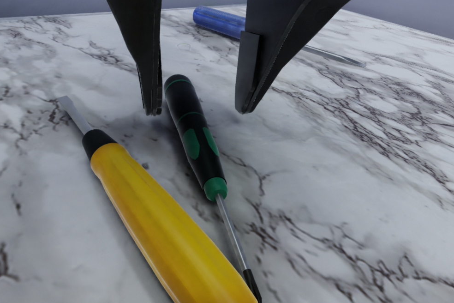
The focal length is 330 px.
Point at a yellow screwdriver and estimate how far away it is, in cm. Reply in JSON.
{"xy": [195, 282], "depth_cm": 8.9}
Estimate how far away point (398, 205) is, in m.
0.156
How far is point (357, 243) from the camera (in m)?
0.133
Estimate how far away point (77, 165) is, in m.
0.152
